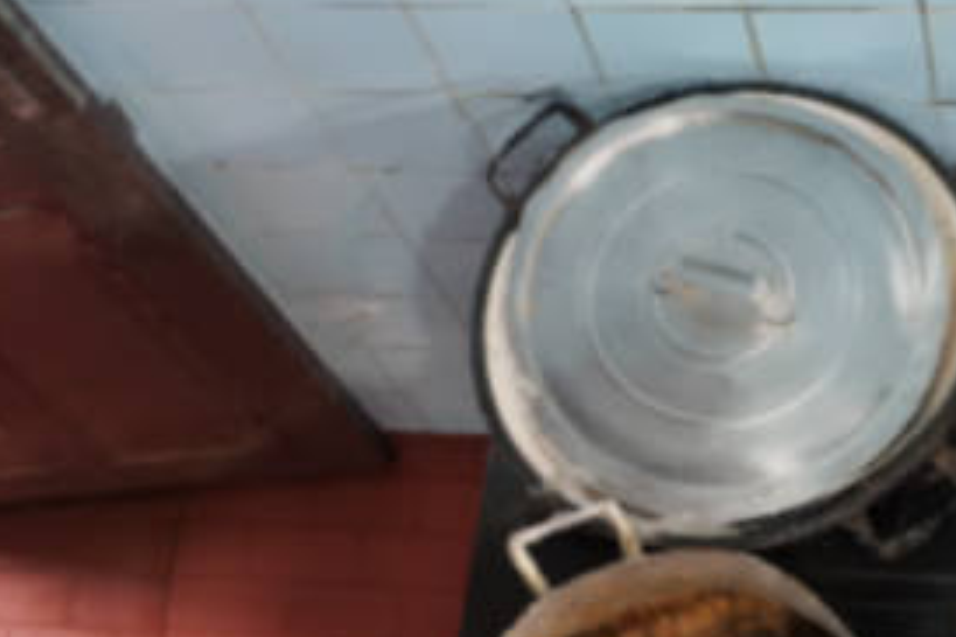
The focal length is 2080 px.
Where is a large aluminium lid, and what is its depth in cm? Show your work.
Position in the image: (786, 274)
Opposite edges: (500, 308), (948, 308)
Apparent span = 948 - 500 = 448 px
Physical span: about 38.3 cm
Depth = focal length * physical span / apparent span = 2080 * 38.3 / 448 = 177.8 cm
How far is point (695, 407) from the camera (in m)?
1.738
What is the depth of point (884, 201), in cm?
179.6
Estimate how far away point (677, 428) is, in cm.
173.6
